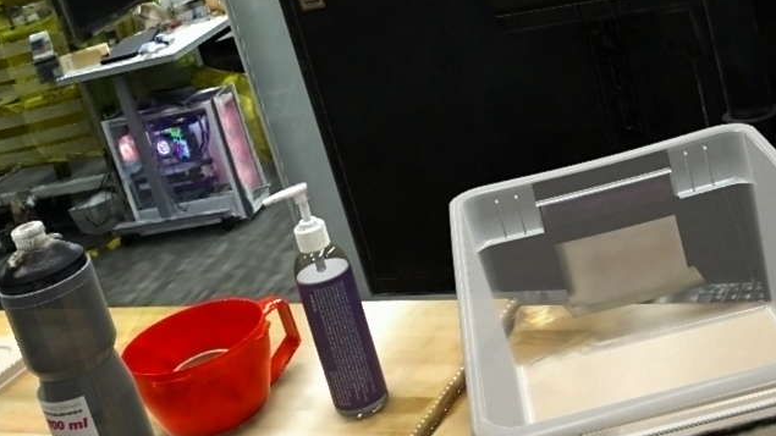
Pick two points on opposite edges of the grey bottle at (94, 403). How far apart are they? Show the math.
Physical span ≈ 7.2 cm
Opposite edges: (46, 422), (137, 388)
Span in the image = √((137 - 46)² + (422 - 388)²) = 97 px
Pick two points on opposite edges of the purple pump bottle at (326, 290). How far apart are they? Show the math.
Physical span ≈ 21.2 cm
Opposite edges: (290, 186), (369, 413)
Span in the image = √((369 - 290)² + (413 - 186)²) = 240 px
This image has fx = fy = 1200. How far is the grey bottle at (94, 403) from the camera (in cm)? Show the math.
Distance from the camera = focal length × physical span / span in the image = 1200 × 7.2 / 97 = 89.1 cm
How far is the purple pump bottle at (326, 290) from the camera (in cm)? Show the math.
Distance from the camera = focal length × physical span / span in the image = 1200 × 21.2 / 240 = 106.0 cm
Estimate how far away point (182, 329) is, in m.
1.167
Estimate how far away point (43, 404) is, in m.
0.922
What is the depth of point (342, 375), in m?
1.031
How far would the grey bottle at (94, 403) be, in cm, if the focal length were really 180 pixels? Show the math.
Distance from the camera = focal length × physical span / span in the image = 180 × 7.2 / 97 = 13.4 cm
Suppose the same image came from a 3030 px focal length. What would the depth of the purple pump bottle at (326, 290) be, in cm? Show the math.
Distance from the camera = focal length × physical span / span in the image = 3030 × 21.2 / 240 = 267.6 cm
